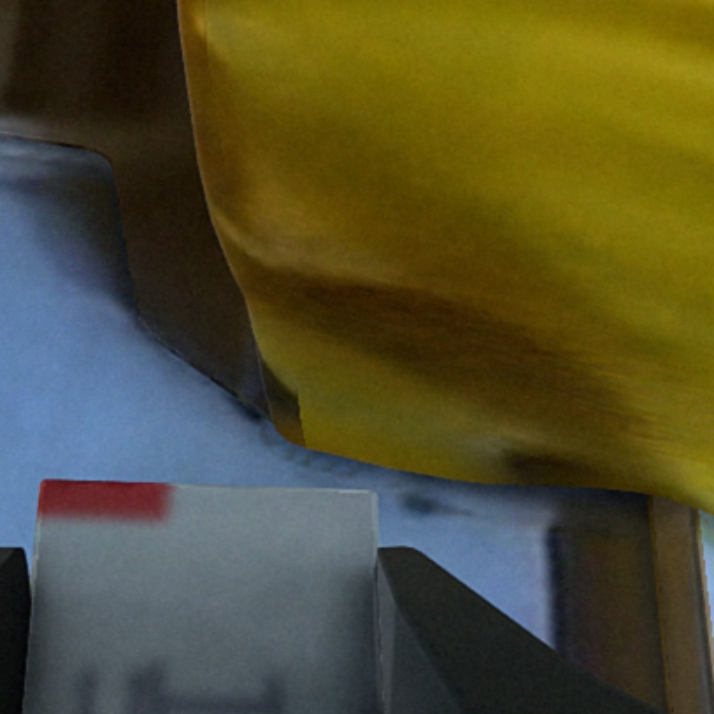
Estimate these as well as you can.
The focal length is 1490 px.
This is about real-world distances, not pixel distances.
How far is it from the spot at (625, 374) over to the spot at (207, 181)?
Around 4.2 centimetres.
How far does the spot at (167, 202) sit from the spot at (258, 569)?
Around 10.2 centimetres.
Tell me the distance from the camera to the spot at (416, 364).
Around 15.8 centimetres.
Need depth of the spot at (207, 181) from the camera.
Around 13.4 centimetres.
